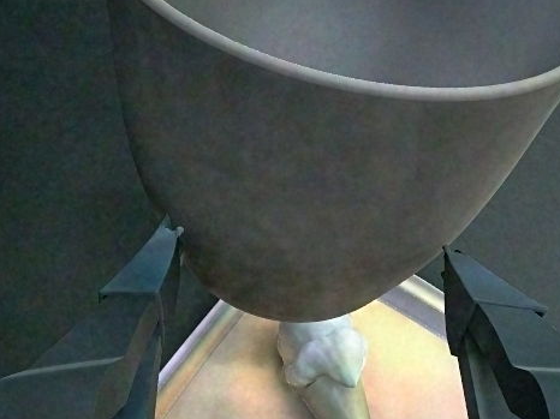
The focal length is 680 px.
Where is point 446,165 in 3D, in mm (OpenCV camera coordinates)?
(36, -10, 143)

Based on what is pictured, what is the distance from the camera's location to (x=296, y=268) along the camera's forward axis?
17.2 cm

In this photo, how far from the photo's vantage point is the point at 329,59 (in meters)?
0.252

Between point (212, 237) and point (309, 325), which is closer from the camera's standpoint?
point (212, 237)

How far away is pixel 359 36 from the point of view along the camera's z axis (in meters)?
0.244

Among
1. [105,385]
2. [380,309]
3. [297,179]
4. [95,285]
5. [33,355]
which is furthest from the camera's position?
[380,309]

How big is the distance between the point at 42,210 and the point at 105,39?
17.4cm

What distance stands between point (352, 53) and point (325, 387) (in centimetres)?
14.4

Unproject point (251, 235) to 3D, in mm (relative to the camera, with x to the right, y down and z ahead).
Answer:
(-7, 6, 165)

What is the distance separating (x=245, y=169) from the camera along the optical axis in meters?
0.148

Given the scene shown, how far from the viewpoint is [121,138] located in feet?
1.366

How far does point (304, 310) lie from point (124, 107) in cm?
7.8

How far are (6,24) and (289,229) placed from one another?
38.4 centimetres

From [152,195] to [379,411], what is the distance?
0.189 m

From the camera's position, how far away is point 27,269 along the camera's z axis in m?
0.332

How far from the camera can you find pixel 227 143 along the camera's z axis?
14.4 cm

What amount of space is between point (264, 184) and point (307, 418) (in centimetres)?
19.3

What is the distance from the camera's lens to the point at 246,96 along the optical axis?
0.132 meters

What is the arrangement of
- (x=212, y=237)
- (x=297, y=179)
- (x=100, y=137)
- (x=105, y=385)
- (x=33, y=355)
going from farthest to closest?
(x=100, y=137) → (x=33, y=355) → (x=212, y=237) → (x=297, y=179) → (x=105, y=385)

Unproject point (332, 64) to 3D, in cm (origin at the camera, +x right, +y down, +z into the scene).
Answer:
(2.0, -5.4, 25.2)

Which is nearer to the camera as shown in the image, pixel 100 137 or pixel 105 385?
pixel 105 385

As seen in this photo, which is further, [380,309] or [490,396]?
[380,309]

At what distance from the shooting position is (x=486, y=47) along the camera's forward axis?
0.213 metres
